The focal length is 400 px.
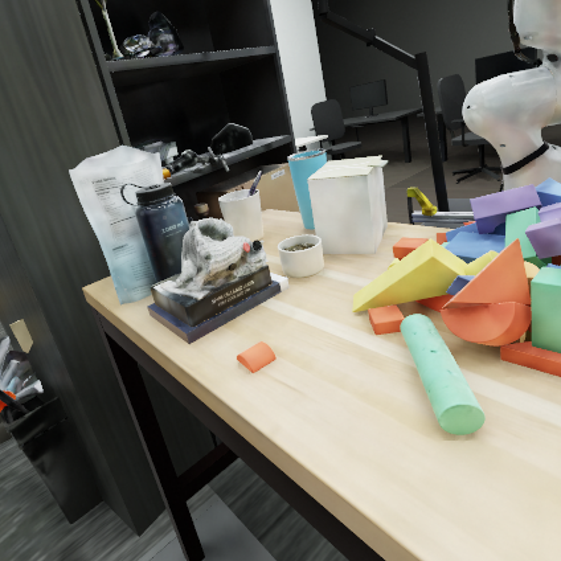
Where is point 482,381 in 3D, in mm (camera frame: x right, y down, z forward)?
(201, 97, 452)

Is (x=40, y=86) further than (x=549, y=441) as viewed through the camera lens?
Yes

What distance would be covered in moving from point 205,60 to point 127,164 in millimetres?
814

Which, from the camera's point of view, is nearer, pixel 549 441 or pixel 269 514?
pixel 549 441

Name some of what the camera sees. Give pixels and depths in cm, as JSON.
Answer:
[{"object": "small white bowl", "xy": [299, 248], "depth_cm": 76.0}, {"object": "red block", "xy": [488, 287], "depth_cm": 45.3}, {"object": "box", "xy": [357, 226], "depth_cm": 76.3}]

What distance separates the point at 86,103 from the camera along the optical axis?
1.01 metres

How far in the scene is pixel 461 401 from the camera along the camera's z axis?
38.4 centimetres

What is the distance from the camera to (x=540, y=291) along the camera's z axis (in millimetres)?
427

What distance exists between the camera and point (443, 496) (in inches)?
13.76

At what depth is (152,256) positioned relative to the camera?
71.8 cm

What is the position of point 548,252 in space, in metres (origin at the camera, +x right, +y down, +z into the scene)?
(0.301, -0.040, 0.496)

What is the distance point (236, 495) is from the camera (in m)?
1.49

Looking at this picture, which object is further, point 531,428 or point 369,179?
point 369,179

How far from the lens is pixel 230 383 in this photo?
19.98 inches

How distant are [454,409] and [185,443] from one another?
132.4 cm

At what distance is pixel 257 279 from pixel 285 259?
0.09m

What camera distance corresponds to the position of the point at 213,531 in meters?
1.38

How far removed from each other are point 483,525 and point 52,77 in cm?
119.6
